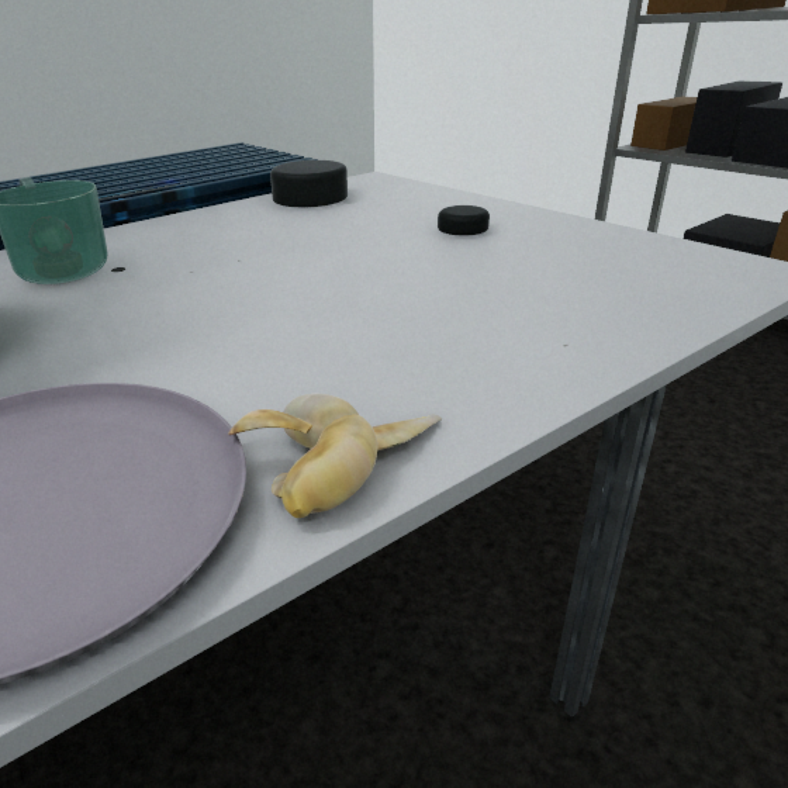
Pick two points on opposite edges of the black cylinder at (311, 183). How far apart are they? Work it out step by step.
Real size ≈ 12.0 cm
Endpoints: (271, 183), (347, 183)
Size in pixels = 347 - 271 = 76 px
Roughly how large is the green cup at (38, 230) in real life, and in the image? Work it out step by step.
Real size ≈ 11.2 cm
Endpoints: (1, 237), (102, 220)
Size in pixels = √((102 - 1)² + (237 - 220)²) = 102 px
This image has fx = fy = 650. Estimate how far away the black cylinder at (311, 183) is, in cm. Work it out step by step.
Distance = focal length · real size / size in pixels = 650 · 12.0 / 76 = 102.6 cm
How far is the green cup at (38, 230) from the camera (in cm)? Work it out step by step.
Distance = focal length · real size / size in pixels = 650 · 11.2 / 102 = 71.4 cm
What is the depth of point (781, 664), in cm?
110.0
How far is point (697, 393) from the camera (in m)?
1.864
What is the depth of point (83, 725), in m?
1.068
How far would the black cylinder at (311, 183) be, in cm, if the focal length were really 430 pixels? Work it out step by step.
Distance = focal length · real size / size in pixels = 430 · 12.0 / 76 = 67.9 cm
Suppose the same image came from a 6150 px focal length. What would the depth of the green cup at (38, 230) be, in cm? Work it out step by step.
Distance = focal length · real size / size in pixels = 6150 · 11.2 / 102 = 675.3 cm
